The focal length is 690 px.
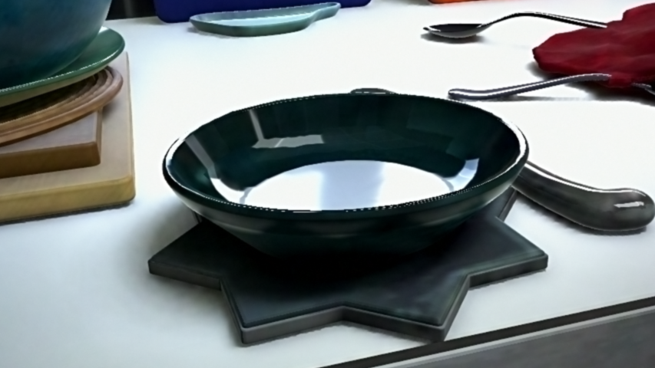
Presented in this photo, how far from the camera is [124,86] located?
0.435 meters

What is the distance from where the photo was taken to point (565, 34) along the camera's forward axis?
19.20 inches

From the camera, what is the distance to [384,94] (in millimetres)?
304

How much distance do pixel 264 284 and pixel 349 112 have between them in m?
0.112

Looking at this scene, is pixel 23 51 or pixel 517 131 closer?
pixel 517 131

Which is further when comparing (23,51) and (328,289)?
(23,51)

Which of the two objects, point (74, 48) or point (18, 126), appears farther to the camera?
point (74, 48)

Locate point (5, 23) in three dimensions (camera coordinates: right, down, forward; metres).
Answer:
(-0.136, -0.068, 0.296)

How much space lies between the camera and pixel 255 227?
0.202m

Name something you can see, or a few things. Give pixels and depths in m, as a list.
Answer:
- small wooden board (67, 154): 0.300 m
- large spoon (476, 29): 0.558 m
- dark mat (298, 299): 0.207 m
- long serving utensil (609, 205): 0.248 m
- dark green dish (416, 191): 0.260 m

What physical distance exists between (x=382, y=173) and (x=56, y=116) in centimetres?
15.6

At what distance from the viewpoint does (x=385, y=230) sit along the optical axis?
0.652 feet

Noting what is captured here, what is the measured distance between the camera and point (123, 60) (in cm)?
50.4

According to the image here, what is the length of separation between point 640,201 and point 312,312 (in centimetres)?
12.9

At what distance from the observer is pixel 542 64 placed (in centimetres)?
45.3

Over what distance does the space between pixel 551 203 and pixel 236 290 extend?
12.6cm

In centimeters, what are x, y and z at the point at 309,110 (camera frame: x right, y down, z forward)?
(-0.8, -3.2, 30.3)

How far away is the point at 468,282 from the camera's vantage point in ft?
0.713
